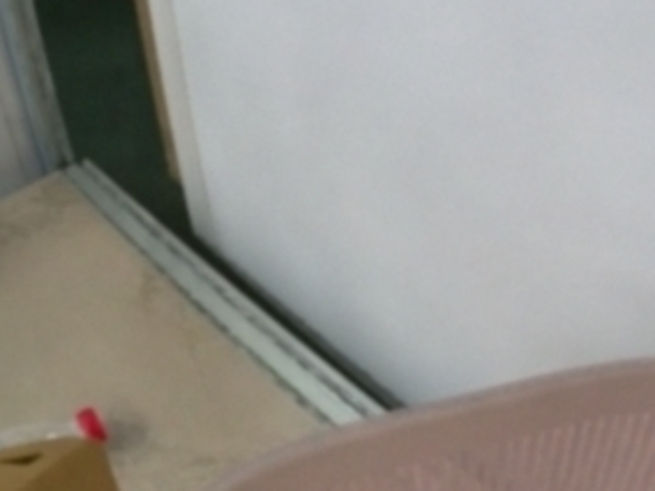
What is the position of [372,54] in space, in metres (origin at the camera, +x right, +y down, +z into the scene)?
(0.028, -0.128, 0.476)

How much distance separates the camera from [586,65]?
0.34 metres

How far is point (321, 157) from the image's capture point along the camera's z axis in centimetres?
58.9

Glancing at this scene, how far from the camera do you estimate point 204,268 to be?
79.5 cm

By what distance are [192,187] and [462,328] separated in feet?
1.48

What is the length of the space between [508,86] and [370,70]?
0.12 meters

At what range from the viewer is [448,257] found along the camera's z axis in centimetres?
50.5

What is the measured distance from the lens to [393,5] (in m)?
0.44

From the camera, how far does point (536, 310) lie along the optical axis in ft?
1.48

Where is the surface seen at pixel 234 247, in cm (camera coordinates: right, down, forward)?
(-10.8, 0.3, 84.1)

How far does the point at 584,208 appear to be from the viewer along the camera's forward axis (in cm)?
38.0

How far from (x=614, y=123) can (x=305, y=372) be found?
40.3cm

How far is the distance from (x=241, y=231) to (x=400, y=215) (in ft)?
1.01

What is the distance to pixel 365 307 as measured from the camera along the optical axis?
640 mm

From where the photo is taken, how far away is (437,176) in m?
0.48

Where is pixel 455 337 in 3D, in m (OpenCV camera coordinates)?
(0.097, 0.070, 0.543)

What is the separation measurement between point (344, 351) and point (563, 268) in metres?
0.34

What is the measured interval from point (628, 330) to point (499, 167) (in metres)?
0.12
